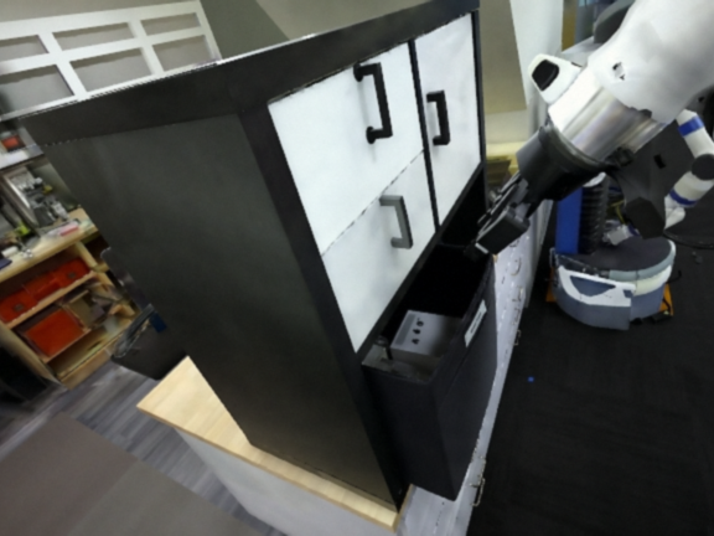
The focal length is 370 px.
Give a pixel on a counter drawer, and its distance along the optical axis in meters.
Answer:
(513, 289), 1.654 meters

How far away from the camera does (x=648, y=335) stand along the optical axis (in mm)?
1849

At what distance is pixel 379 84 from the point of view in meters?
0.443

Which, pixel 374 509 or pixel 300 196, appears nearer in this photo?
pixel 300 196

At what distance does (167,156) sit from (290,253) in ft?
0.524

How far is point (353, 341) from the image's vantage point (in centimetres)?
51.1

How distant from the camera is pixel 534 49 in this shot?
1641 mm

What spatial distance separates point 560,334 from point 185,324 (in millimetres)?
1962

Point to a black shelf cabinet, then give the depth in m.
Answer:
[262, 289], 0.453 m

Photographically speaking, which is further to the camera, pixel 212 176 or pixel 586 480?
pixel 586 480

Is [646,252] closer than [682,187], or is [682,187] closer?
[682,187]

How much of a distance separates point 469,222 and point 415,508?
735 mm

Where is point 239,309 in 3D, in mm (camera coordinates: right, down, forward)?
(-159, 57, 511)

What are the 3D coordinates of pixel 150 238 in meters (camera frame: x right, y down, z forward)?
(-0.279, -0.039, 0.513)

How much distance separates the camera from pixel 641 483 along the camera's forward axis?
53.27 inches

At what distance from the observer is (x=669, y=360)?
1.712 metres

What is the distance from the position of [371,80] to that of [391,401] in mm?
446

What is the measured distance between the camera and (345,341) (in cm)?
48.1

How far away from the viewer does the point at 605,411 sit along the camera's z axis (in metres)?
1.599
